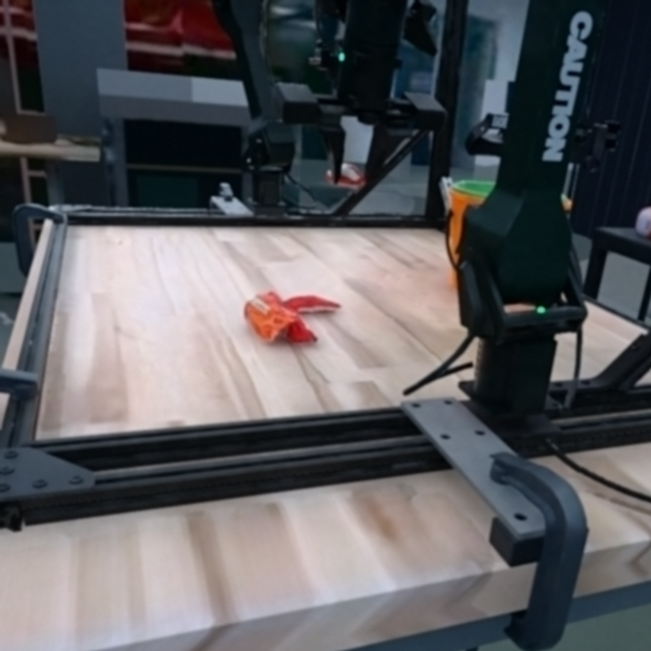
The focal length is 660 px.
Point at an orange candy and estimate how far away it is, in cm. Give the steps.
Position in the image: (268, 316)
Edges: (252, 329), (282, 300)
Apparent size = √((282 - 252)² + (329 - 300)²) = 42 px
Physical size ≈ 4.9 cm
Distance = focal length · physical size / apparent size = 660 · 4.9 / 42 = 77.0 cm
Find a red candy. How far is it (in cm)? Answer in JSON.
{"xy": [303, 307], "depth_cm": 81.2}
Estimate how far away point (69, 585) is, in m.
0.36
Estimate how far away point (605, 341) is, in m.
0.83
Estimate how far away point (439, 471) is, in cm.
50.4
